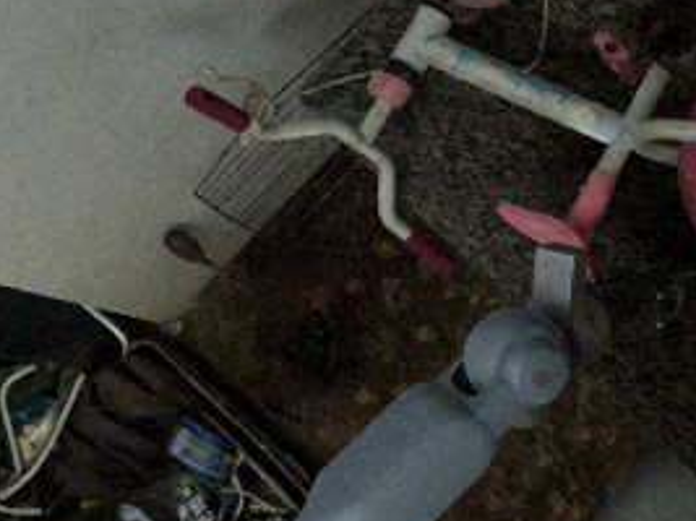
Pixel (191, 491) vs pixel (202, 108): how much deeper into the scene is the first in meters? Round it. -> 0.8 m
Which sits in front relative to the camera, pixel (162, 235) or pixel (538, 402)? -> pixel (538, 402)
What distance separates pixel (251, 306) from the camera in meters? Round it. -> 2.9 m
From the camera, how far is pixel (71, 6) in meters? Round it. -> 1.7 m
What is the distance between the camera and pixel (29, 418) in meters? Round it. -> 2.8 m
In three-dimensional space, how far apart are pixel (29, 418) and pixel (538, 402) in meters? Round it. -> 1.4 m
